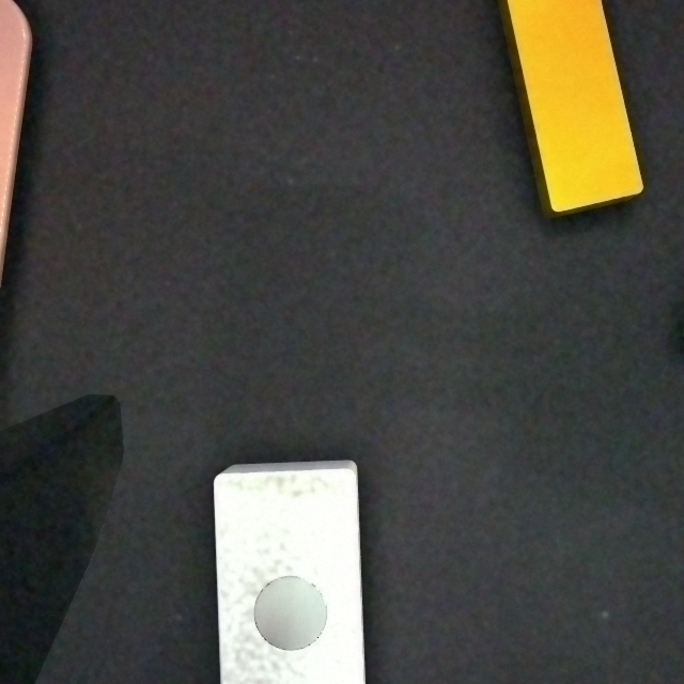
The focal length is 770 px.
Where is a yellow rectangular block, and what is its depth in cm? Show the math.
Location: (574, 122)
Edges: (520, 110), (620, 88)
Size in the image = √((620 - 520)² + (110 - 88)²) = 102 px
Actual size ≈ 2.6 cm
Distance from the camera = focal length · actual size / size in the image = 770 · 2.6 / 102 = 19.6 cm
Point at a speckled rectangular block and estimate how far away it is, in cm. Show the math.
Location: (259, 535)
Edges: (216, 577), (361, 571)
Size in the image = √((361 - 216)² + (577 - 571)²) = 145 px
Actual size ≈ 3.6 cm
Distance from the camera = focal length · actual size / size in the image = 770 · 3.6 / 145 = 19.1 cm
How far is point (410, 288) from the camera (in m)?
0.216
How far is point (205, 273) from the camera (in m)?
0.218
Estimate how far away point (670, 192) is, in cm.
21.4
